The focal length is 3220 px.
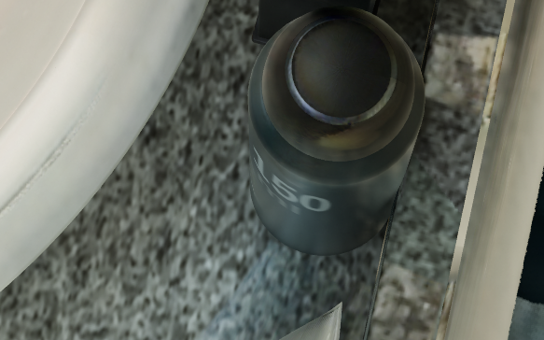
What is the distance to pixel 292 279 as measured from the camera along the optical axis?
37.20 inches

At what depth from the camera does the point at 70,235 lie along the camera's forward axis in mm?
946

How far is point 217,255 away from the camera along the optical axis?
3.103 feet

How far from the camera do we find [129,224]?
0.947 m

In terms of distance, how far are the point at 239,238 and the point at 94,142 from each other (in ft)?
0.443

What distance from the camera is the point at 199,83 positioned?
3.126 feet

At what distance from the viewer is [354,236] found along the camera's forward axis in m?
0.910

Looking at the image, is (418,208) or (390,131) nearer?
(390,131)

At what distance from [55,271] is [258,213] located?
6.2 cm

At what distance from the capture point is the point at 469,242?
2.762 feet

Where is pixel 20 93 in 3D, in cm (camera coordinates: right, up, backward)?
(-6.5, 2.0, -83.1)

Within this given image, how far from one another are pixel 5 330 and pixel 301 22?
0.706ft

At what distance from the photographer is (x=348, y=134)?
75.8 cm

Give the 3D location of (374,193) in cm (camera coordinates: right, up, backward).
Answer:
(2.6, -0.6, -83.0)

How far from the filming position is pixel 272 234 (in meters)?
0.943

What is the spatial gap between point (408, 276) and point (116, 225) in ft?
0.359

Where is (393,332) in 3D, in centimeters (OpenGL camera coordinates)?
(3.3, -4.4, -87.4)

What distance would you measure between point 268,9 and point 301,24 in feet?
0.483

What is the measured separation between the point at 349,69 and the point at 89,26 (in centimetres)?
8.2
